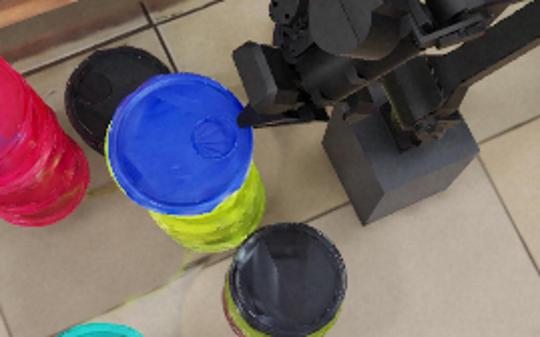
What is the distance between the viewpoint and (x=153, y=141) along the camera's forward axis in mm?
932

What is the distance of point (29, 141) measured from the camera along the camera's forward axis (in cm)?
107.9

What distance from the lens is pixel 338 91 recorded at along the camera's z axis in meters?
0.864

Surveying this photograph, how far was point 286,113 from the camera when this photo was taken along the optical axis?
0.871 m

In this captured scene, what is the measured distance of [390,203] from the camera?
1275mm

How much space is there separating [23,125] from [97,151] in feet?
1.002

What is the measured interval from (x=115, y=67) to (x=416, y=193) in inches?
17.44

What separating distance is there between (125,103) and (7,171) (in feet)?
0.685

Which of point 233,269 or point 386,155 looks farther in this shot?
point 386,155

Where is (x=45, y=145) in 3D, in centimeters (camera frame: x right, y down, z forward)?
(-25.0, -2.6, 107.9)

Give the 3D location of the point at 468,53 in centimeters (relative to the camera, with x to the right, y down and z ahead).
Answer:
(21.8, -12.7, 103.2)

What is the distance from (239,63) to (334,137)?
0.498 meters

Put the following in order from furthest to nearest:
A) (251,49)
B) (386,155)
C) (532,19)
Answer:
(386,155)
(532,19)
(251,49)

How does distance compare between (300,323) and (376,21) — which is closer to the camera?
(376,21)

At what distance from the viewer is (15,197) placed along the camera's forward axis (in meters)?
1.236

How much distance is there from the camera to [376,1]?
745mm

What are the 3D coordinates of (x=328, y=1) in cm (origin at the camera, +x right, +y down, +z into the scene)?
(4.7, -13.5, 76.7)

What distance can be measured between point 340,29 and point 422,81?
0.307 m

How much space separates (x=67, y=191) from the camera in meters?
1.302

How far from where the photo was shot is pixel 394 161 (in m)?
1.193

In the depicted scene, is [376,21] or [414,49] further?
[414,49]

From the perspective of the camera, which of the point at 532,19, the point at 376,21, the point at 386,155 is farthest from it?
the point at 386,155

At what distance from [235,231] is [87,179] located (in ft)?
0.699
